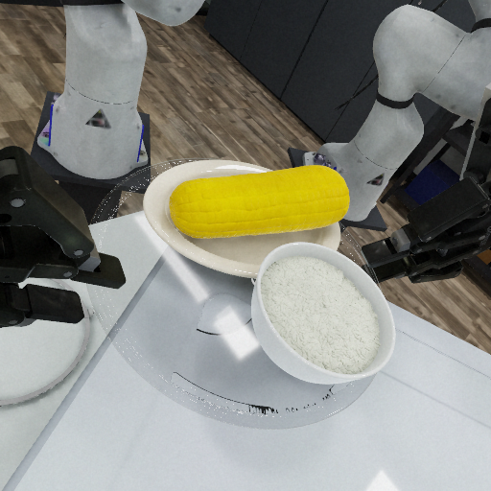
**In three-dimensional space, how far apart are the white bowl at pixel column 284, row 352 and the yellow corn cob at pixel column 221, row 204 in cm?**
About 11.7 cm.

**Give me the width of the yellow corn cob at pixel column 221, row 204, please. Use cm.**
About 4.8 cm.

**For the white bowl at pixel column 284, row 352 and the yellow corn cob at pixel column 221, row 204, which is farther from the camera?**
The yellow corn cob.

